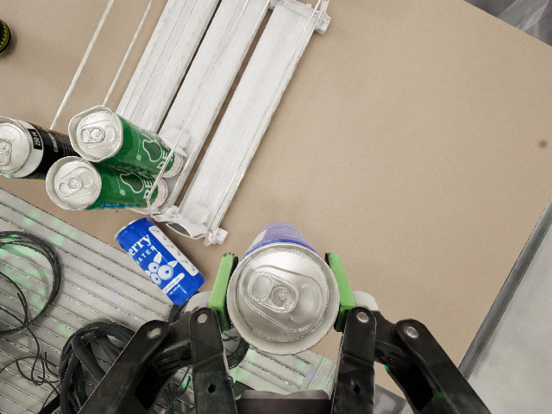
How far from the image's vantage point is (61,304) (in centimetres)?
49.2

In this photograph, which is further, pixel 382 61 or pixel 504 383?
pixel 504 383

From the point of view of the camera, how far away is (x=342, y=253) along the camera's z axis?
345 millimetres

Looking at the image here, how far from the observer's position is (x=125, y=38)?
1.124 ft

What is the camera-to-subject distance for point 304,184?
0.344 meters

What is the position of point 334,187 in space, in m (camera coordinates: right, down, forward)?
(0.091, -0.031, 0.344)

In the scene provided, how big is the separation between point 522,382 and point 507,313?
313 millimetres

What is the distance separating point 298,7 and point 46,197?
0.490 meters

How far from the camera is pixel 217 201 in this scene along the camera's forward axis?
33.6 centimetres

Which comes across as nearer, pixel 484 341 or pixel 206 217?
pixel 206 217

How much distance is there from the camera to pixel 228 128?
0.334 meters

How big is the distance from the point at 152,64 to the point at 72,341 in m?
0.545

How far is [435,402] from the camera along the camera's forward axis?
0.251 feet

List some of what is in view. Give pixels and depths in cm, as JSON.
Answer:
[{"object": "water can", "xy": [297, 284], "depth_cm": 10.3}, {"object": "green can", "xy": [97, 142], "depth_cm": 20.5}, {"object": "thick cable coil", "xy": [65, 408], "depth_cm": 44.7}, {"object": "white can rack", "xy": [154, 92], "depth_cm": 33.4}]

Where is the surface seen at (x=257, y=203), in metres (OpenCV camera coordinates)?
(-0.029, -0.005, 0.345)

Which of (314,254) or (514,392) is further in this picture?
(514,392)

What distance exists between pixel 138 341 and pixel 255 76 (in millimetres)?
353

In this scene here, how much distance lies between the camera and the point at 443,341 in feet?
1.136
